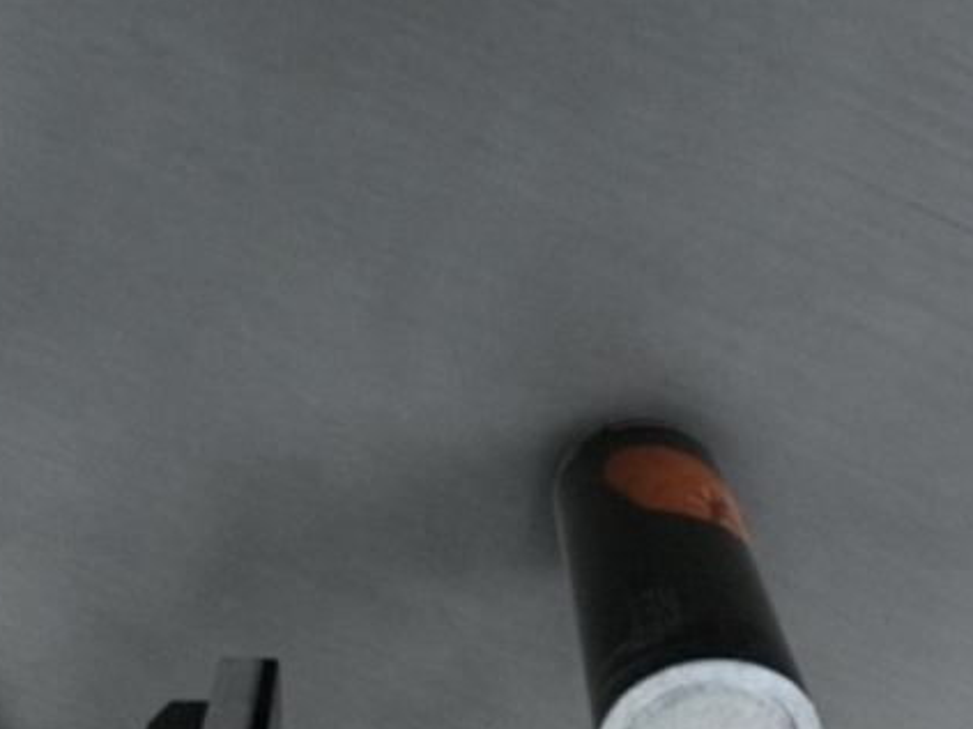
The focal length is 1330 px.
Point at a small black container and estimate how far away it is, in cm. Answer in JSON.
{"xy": [675, 562], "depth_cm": 26.2}
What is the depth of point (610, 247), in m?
0.296
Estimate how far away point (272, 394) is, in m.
0.318
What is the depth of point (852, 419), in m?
0.313
